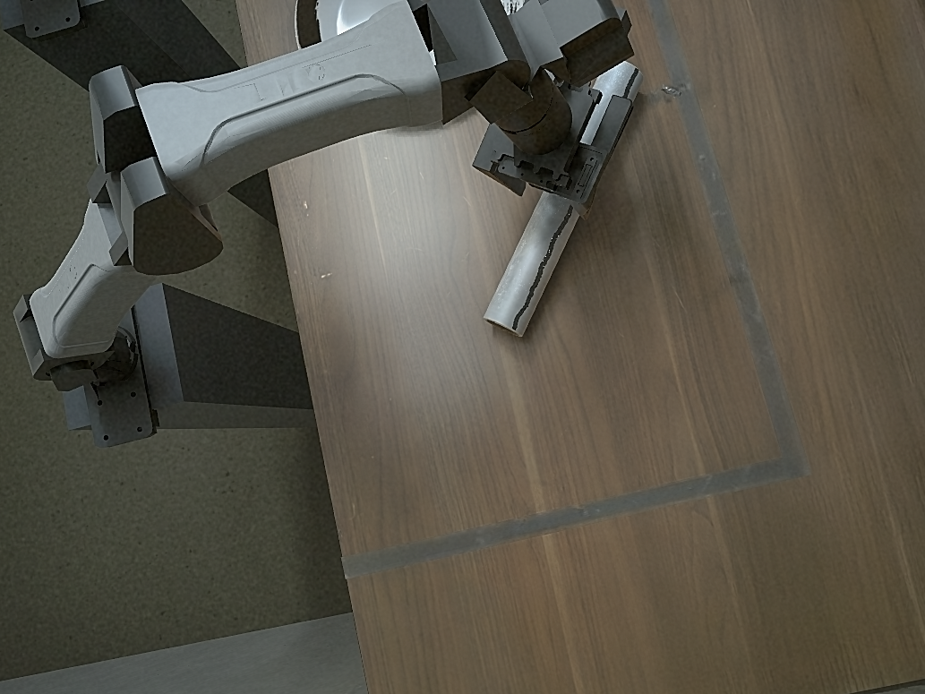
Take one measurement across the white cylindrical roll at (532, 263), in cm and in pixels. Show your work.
True span ≈ 4.5 cm
Opposite edges: (513, 254), (552, 273)
Span in the image = √((552 − 513)² + (273 − 254)²) = 43 px
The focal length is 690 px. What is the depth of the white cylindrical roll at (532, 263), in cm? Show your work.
Depth = focal length × true span ÷ span in the image = 690 × 4.5 ÷ 43 = 72.2 cm
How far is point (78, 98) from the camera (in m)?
1.79
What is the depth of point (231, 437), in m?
1.66
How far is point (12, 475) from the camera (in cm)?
170.5
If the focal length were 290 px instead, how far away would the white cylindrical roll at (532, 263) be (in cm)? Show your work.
Depth = focal length × true span ÷ span in the image = 290 × 4.5 ÷ 43 = 30.3 cm
